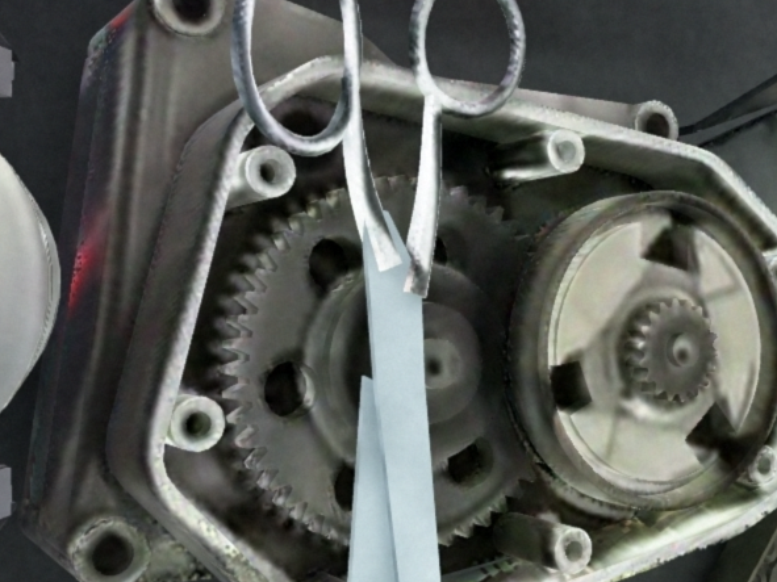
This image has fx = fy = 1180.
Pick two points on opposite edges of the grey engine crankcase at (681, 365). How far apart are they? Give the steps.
True size ≈ 12.9 cm
Opposite edges: (667, 106), (692, 552)
Size in pixels = √((692 - 667)² + (552 - 106)²) = 447 px
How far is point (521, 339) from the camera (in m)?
0.293
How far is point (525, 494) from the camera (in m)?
0.318
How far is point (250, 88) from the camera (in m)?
0.244
